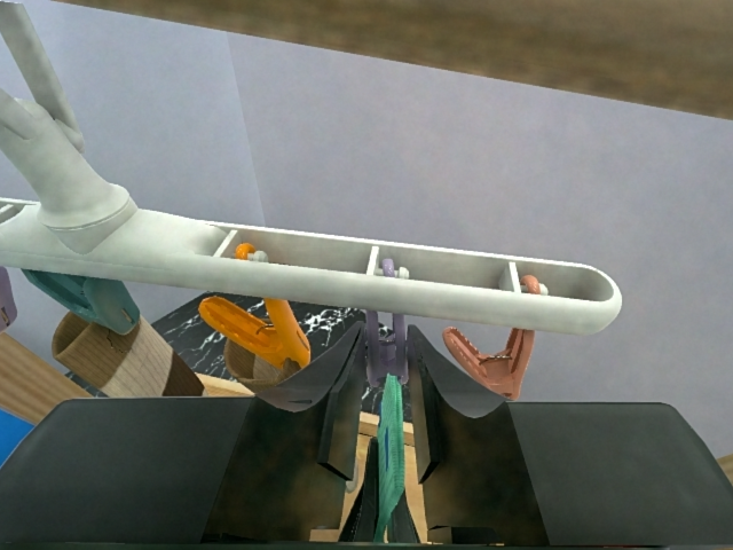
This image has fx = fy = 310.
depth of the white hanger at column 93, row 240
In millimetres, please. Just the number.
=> 109
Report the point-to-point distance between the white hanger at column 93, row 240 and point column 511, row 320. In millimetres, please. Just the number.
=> 140
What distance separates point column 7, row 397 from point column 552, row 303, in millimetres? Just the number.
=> 415
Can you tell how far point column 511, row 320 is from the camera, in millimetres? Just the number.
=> 100
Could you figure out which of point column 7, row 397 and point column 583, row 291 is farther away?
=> point column 7, row 397
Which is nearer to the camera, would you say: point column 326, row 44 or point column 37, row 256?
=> point column 326, row 44
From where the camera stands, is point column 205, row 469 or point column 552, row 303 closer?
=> point column 205, row 469
